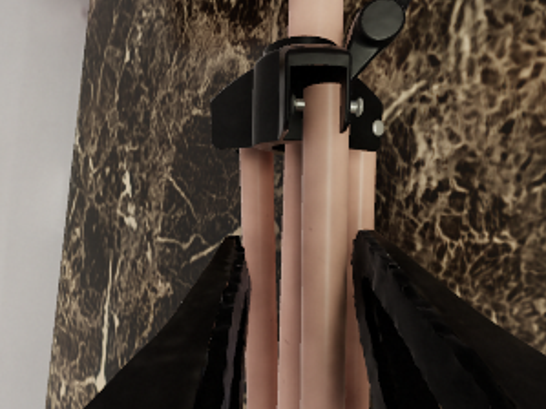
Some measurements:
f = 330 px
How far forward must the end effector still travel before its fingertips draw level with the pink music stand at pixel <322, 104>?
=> 0.7 inches
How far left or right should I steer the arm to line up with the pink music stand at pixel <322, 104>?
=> right by 0.2 inches
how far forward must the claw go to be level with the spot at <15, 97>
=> 8.4 inches
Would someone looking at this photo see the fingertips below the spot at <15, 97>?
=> yes
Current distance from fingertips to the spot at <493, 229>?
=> 2.9 inches
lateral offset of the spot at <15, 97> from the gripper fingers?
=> left by 8.9 inches
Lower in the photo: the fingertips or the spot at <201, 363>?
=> the spot at <201, 363>
